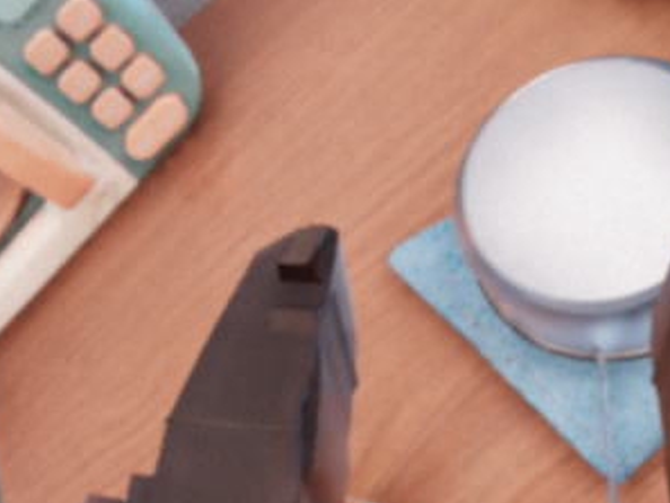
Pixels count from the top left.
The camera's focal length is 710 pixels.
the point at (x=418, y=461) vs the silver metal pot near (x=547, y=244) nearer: the silver metal pot near (x=547, y=244)
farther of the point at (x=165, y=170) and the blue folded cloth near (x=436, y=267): the point at (x=165, y=170)
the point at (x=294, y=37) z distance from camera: 0.353 m
